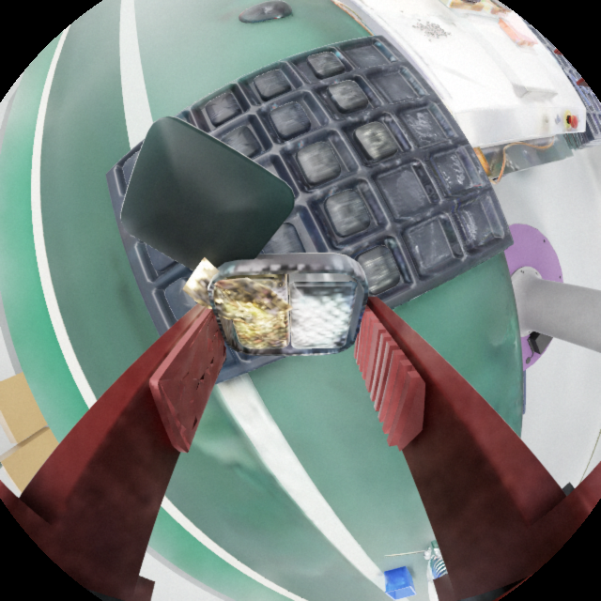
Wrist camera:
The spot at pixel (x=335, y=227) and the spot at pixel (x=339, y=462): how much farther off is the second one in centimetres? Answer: 6.6 cm, approximately.
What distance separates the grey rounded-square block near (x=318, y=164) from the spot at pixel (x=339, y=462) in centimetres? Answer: Approximately 36.3 cm.
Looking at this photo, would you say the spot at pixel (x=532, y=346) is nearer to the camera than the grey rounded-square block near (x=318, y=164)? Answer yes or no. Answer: no
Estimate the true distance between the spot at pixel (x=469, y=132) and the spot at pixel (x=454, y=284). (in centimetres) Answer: About 22.5 cm.
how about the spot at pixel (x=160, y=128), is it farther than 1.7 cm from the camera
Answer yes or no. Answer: yes
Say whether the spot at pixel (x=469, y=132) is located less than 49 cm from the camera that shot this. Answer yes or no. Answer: yes
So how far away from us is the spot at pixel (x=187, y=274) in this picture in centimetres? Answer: Roughly 25.3 cm.
